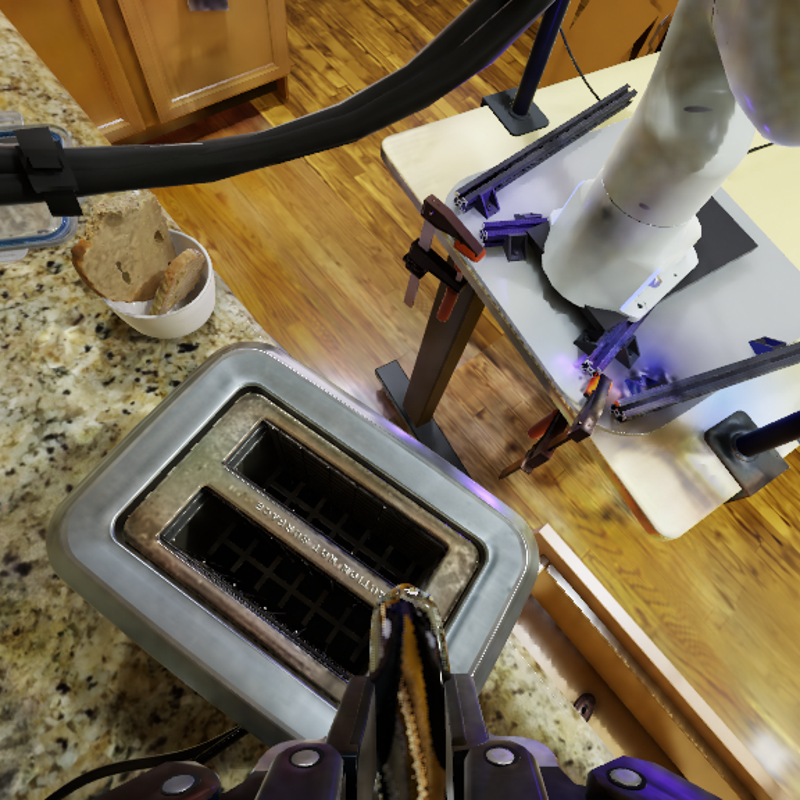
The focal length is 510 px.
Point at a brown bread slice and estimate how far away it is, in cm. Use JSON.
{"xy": [177, 288], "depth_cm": 49.1}
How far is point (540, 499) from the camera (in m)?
1.500
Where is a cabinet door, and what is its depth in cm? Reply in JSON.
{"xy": [204, 47], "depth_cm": 157.1}
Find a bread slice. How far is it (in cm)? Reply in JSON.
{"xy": [115, 243], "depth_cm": 46.5}
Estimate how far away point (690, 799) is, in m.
0.073
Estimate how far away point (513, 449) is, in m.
1.546
